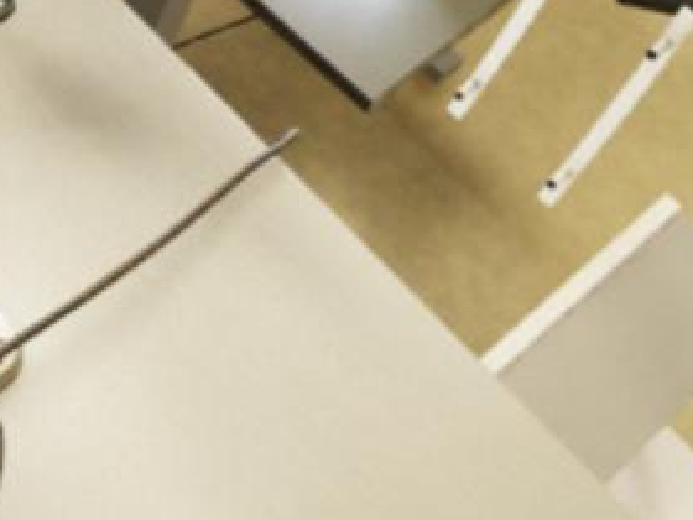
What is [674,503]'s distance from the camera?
3083mm

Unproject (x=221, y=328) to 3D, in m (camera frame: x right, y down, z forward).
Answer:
(-0.123, 0.067, 1.807)

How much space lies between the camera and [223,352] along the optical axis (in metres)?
1.792

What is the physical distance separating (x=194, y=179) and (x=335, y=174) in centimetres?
138.3

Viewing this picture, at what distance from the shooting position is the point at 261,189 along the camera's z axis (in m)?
1.927

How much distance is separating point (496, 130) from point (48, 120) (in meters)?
1.719

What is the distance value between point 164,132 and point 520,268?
4.865 ft

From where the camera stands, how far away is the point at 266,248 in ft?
6.183

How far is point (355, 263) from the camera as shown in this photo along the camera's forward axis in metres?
1.917

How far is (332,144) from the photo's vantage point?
3314mm

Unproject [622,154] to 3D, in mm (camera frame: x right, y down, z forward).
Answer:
(524, -200, 3574)

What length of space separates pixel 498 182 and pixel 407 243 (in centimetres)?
26.7

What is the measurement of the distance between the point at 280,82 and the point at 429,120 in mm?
292

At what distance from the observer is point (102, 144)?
1.883m

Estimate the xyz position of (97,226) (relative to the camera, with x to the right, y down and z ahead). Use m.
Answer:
(-0.249, -0.034, 1.821)

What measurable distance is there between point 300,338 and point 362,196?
1.447 meters

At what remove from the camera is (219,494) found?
1.699m

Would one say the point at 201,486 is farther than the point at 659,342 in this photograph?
No

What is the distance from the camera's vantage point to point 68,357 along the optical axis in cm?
172.1
